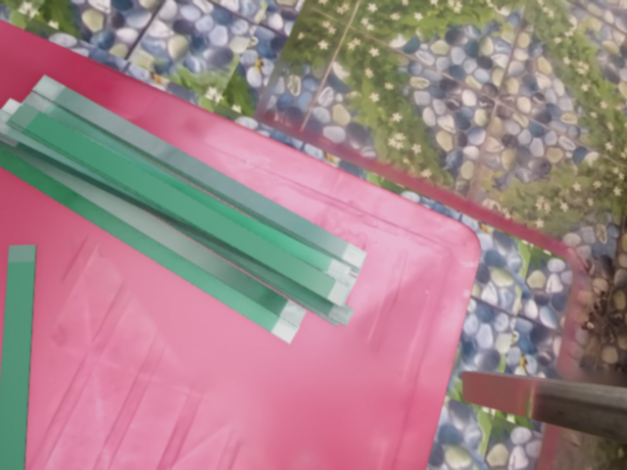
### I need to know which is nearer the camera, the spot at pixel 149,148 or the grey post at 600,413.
the spot at pixel 149,148

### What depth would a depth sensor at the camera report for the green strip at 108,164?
36.3 cm

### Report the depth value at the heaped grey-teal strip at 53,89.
37.6 cm

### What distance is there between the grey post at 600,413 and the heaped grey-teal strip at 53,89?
72.5 cm

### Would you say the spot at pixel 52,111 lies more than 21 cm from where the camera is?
yes

